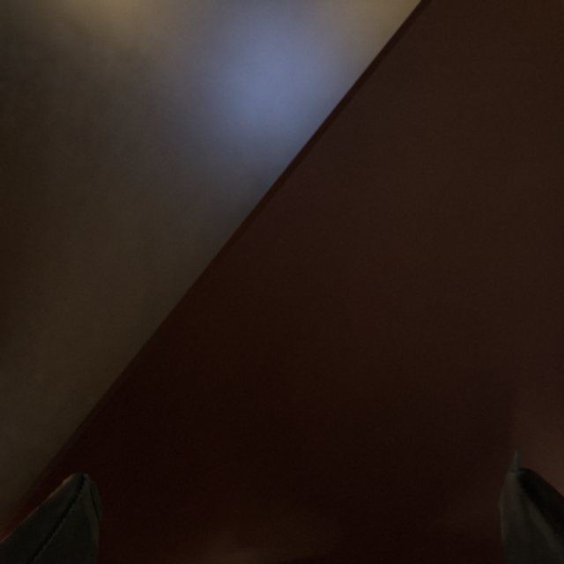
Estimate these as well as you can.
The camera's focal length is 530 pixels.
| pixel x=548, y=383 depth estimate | 173 mm |
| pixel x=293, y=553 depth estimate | 185 mm |
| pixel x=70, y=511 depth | 88 mm |
